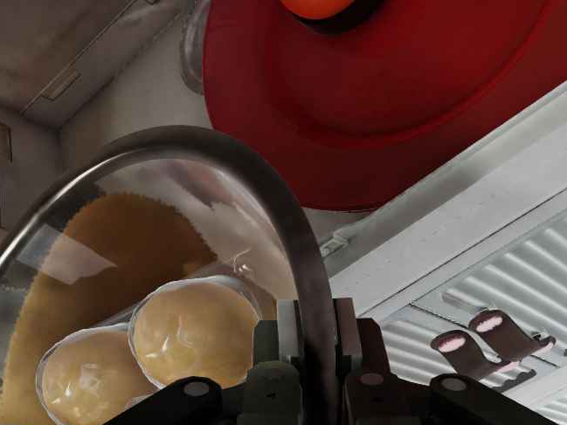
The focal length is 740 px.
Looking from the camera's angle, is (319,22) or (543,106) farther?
(319,22)

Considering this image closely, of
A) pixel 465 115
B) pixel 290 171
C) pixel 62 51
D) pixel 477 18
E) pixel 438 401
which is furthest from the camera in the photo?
pixel 62 51

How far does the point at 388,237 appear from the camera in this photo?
31.0 cm

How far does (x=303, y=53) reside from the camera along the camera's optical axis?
426mm

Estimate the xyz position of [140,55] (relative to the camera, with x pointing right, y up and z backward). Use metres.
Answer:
(-0.108, 0.119, -0.562)

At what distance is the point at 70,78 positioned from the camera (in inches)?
22.40

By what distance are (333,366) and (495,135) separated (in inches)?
5.83

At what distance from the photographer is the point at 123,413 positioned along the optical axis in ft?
0.504

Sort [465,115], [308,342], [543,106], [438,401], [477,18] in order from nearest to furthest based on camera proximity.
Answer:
[438,401] < [308,342] < [543,106] < [465,115] < [477,18]

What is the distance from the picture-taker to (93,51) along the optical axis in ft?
1.807

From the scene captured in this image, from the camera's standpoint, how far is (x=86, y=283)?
31.3 cm

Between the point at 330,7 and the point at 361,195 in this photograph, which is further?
the point at 330,7

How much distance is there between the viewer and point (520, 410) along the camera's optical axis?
153 millimetres

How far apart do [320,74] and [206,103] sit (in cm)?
6.9

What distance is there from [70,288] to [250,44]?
0.633 feet

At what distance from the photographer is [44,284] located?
0.309 metres

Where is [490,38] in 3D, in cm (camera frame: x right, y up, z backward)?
(9.7, 8.2, -34.6)

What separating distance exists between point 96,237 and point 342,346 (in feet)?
0.504

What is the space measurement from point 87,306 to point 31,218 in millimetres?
47

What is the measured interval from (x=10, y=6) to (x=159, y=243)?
294 millimetres

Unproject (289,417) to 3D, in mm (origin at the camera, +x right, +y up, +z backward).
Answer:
(1, -40, -146)

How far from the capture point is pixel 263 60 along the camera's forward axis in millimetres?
432

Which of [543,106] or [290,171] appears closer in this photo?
[543,106]
